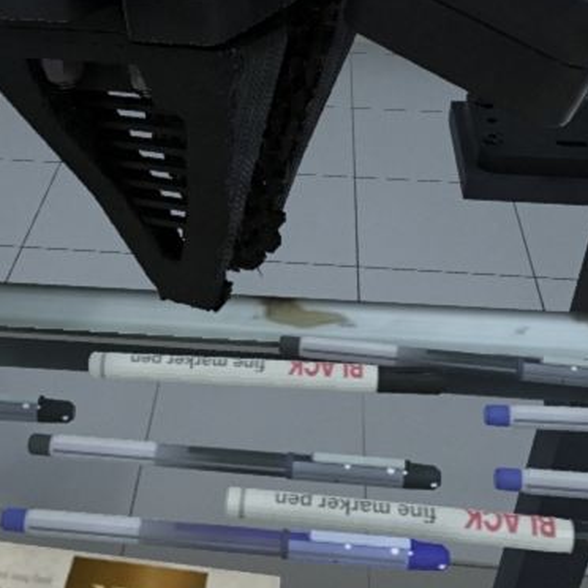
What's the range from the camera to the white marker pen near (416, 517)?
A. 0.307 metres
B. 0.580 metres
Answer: A
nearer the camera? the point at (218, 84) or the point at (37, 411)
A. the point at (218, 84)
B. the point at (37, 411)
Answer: A
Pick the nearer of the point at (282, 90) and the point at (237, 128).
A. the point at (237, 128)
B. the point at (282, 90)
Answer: A
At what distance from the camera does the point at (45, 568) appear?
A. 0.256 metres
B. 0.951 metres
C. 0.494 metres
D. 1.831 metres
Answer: A
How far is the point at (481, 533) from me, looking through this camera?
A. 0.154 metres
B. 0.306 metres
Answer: B
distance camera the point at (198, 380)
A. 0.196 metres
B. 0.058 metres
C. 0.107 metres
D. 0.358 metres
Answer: D
